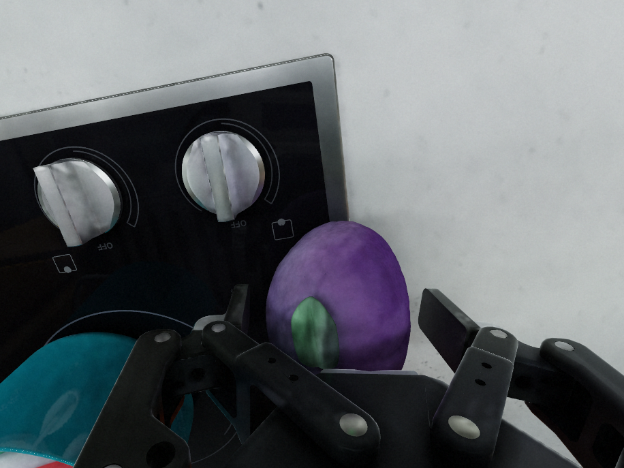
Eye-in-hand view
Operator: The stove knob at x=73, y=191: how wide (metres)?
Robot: 0.041m.
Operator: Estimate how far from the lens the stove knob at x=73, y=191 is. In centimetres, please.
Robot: 15.1cm.
